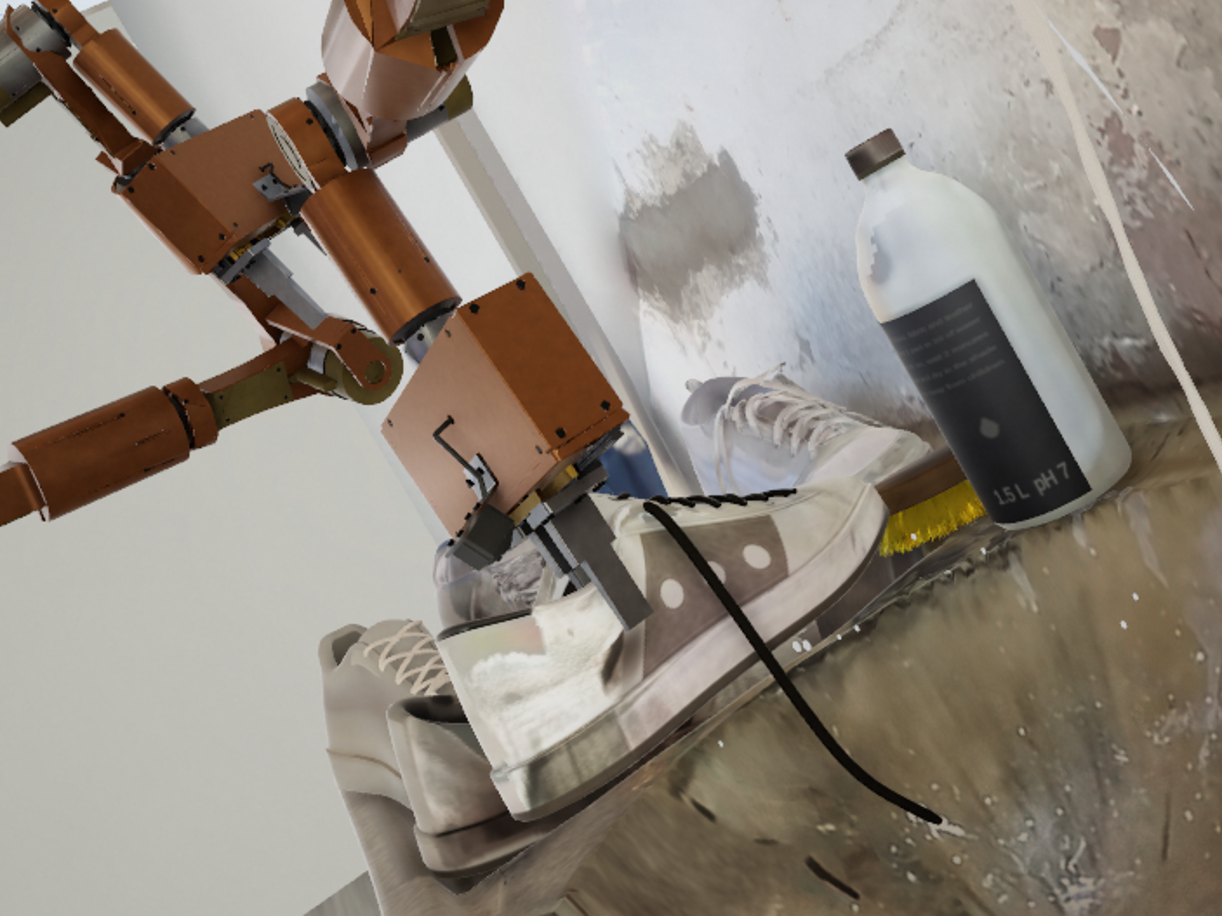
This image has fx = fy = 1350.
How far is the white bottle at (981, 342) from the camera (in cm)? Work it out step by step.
Physical size ≈ 23.0 cm
Edge pixels: (880, 161), (1074, 510)
Size in the image = sqrt((1074 - 880)^2 + (510 - 161)^2) = 399 px
Depth = focal length * physical size / size in the image = 1350 * 23.0 / 399 = 77.8 cm
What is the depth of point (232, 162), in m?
1.02
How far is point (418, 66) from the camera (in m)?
0.50
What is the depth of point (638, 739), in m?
0.63
